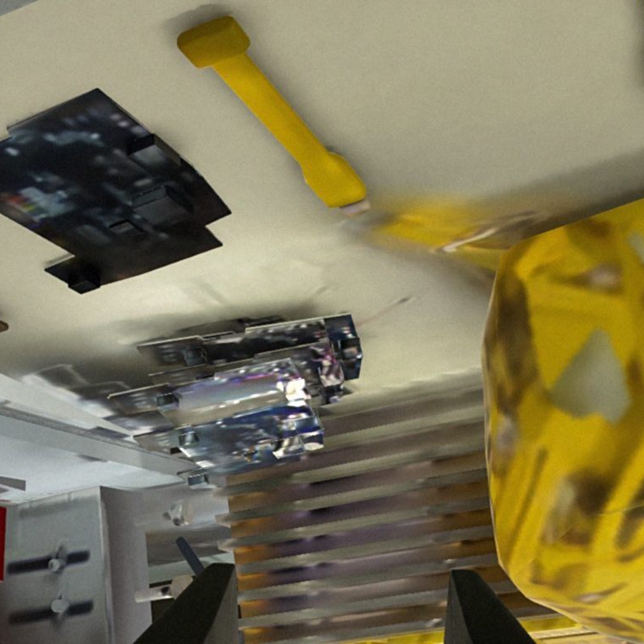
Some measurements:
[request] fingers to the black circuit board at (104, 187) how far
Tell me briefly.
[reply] Looks like 11.6 centimeters.
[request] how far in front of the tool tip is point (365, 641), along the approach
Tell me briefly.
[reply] 16.2 centimeters ahead.
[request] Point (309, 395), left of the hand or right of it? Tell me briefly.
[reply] Left, no doubt.
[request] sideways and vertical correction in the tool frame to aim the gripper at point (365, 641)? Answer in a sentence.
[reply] Move the gripper 0.3 centimeters to the right and 16.5 centimeters down.
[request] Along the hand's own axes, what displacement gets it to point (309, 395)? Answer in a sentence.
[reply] Move 1.3 centimeters to the left, 5.9 centimeters down and 14.8 centimeters forward.
